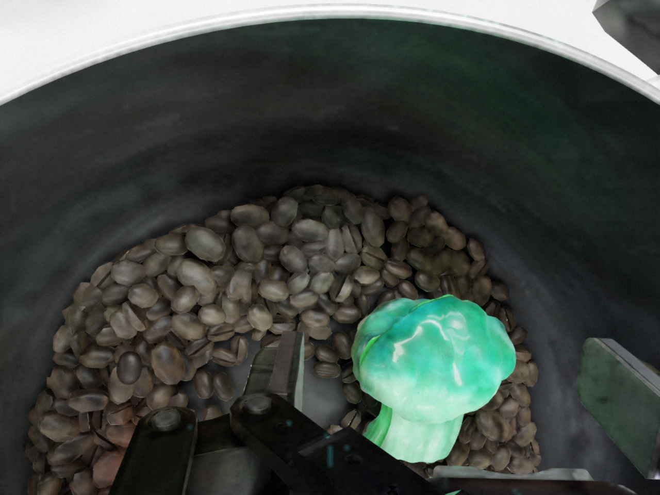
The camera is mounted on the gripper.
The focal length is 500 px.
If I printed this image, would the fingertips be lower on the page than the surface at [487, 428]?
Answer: no
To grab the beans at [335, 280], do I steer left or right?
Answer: left
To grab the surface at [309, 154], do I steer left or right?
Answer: left
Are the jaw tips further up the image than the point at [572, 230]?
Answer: no
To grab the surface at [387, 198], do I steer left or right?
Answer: left
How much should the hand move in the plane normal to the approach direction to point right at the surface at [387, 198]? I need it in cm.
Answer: left by 1 cm, up by 4 cm
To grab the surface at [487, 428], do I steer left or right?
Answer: right
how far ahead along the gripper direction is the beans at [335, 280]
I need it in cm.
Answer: 2 cm
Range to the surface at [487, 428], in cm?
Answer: 19 cm
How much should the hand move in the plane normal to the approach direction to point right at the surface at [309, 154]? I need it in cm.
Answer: left by 4 cm, up by 6 cm
